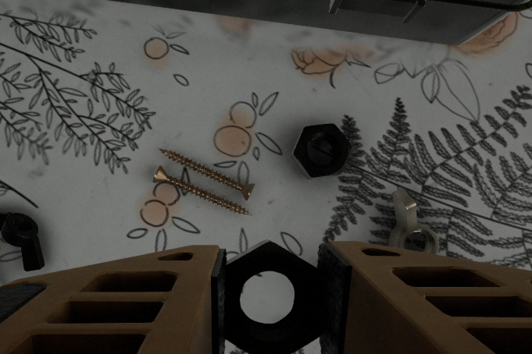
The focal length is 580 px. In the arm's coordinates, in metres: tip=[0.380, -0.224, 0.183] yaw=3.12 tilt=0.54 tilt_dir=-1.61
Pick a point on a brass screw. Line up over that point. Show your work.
Brass screw: pixel (159, 173)
Where the gripper would land: (248, 252)
Gap right in the picture ≈ -0.030 m
Gap up in the picture ≈ 0.027 m
Picture right, in the arm's axes = (cos(yaw), sin(yaw)) = (cos(3.12), sin(3.12)) = (-1.000, 0.022)
Picture up, in the arm's axes = (-sin(yaw), cos(yaw)) = (-0.022, -1.000)
Move = gap right × picture right + gap up × picture up = -0.030 × (-1.000, 0.022) + 0.027 × (-0.022, -1.000) = (0.029, -0.028) m
Goal = tip + move = (0.380, -0.224) + (0.029, -0.028) = (0.409, -0.252) m
Distance to move = √(0.029² + (-0.028)²) = 0.040 m
Lined up already (within 0.02 m)? 0.040 ≥ 0.02, so no
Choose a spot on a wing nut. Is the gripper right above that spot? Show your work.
Wing nut: pixel (412, 224)
Where the gripper would land: (248, 252)
Gap right in the picture ≈ 0.054 m
Gap up in the picture ≈ 0.009 m
Picture right, in the arm's axes = (cos(yaw), sin(yaw)) = (cos(3.12), sin(3.12)) = (-1.000, 0.022)
Picture up, in the arm's axes = (-sin(yaw), cos(yaw)) = (-0.022, -1.000)
Move = gap right × picture right + gap up × picture up = 0.054 × (-1.000, 0.022) + 0.009 × (-0.022, -1.000) = (-0.054, -0.008) m
Goal = tip + move = (0.380, -0.224) + (-0.054, -0.008) = (0.326, -0.232) m
Distance to move = √((-0.054)² + (-0.008)²) = 0.055 m
Lined up (within 0.02 m)? 0.055 ≥ 0.02, so no
